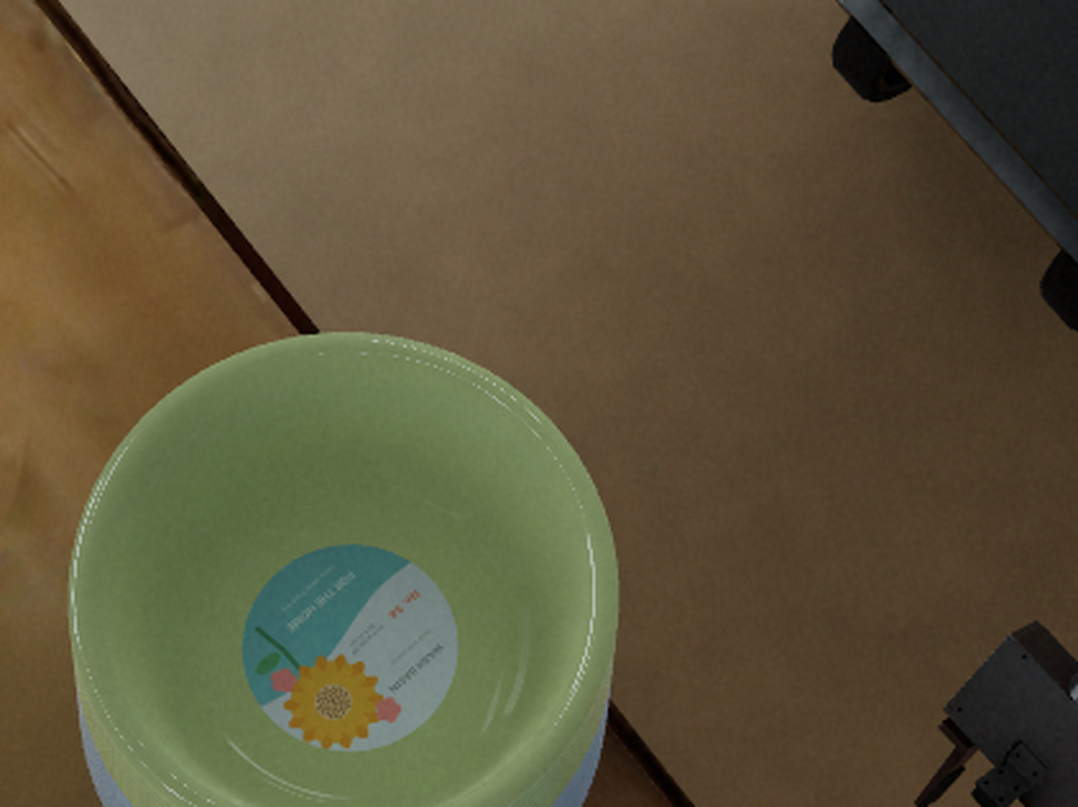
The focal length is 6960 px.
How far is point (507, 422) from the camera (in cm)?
444.1
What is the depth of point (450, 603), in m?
4.534
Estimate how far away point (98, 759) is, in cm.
447.7
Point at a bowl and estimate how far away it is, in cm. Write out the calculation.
Pixel: (323, 506)
Edges: (68, 597), (618, 597)
Size in pixels = 618 - 68 = 550 px
Real size: about 34.6 cm
Distance = focal length * real size / size in pixels = 6960 * 34.6 / 550 = 437.8 cm
